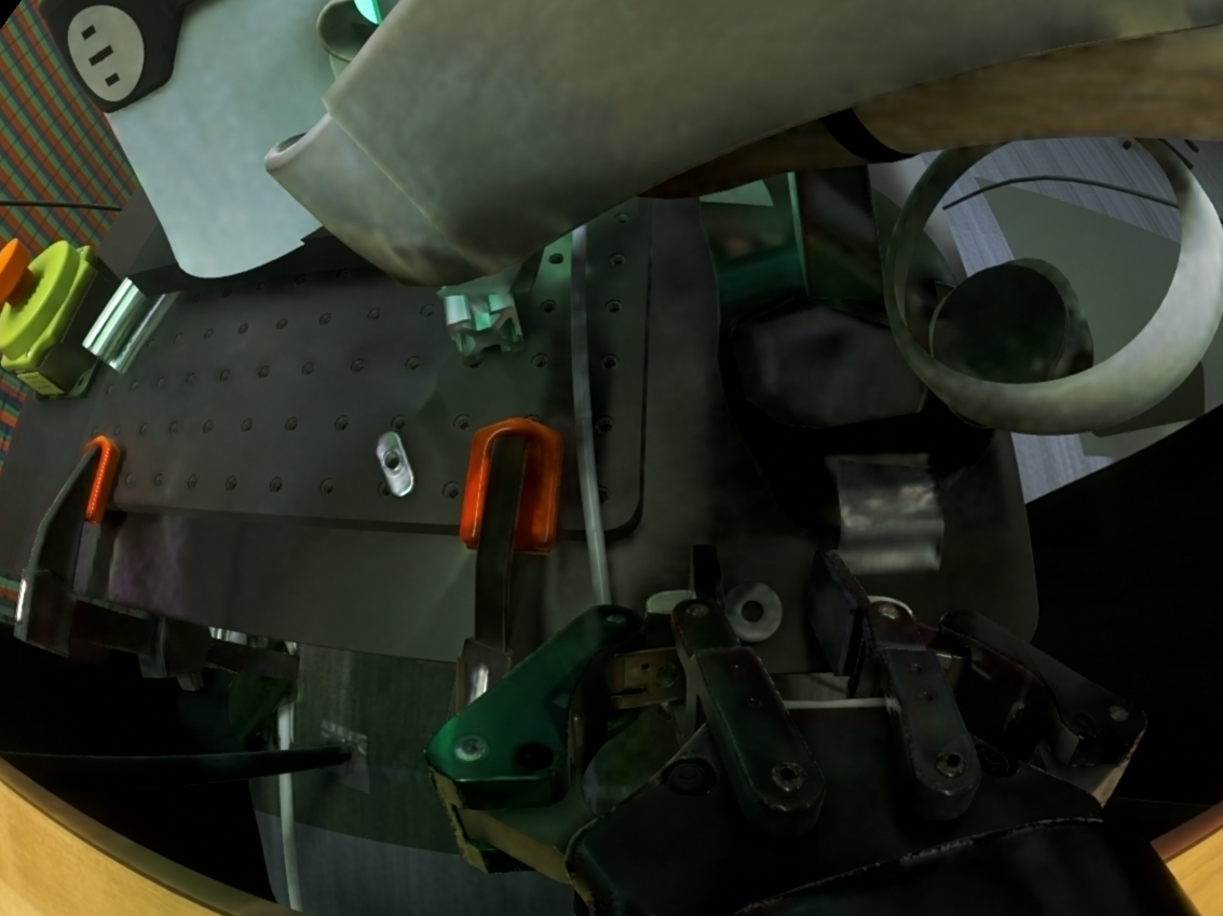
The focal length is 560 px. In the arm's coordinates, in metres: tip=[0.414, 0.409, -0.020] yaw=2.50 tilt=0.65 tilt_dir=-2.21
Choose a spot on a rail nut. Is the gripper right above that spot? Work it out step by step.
Rail nut: pixel (403, 475)
Where the gripper would land: (755, 582)
Gap right in the image ≈ -0.120 m
Gap up in the image ≈ 0.027 m
Image right, in the arm's axes = (cos(yaw), sin(yaw)) = (cos(2.50), sin(2.50)) = (-0.801, 0.598)
Image up, in the arm's axes = (-sin(yaw), cos(yaw)) = (-0.598, -0.801)
Move = gap right · image right + gap up · image up = -0.120 · (-0.801, 0.598) + 0.027 · (-0.598, -0.801) = (0.080, -0.093) m
New position = tip + move = (0.414, 0.409) + (0.080, -0.093) = (0.494, 0.316) m
Length of the move = √(0.080² + (-0.093)²) = 0.123 m
Lined up (within 0.02 m)? 0.123 ≥ 0.02, so no
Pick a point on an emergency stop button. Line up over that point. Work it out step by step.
Emergency stop button: pixel (73, 277)
Where the gripper would land: (755, 582)
Gap right in the image ≈ -0.380 m
Gap up in the image ≈ 0.127 m
Image right, in the arm's axes = (cos(yaw), sin(yaw)) = (cos(2.50), sin(2.50)) = (-0.801, 0.598)
Image up, in the arm's axes = (-sin(yaw), cos(yaw)) = (-0.598, -0.801)
Move = gap right · image right + gap up · image up = -0.380 · (-0.801, 0.598) + 0.127 · (-0.598, -0.801) = (0.228, -0.329) m
New position = tip + move = (0.414, 0.409) + (0.228, -0.329) = (0.642, 0.080) m
Length of the move = √(0.228² + (-0.329)²) = 0.400 m
Lined up already (within 0.02 m)? 0.400 ≥ 0.02, so no
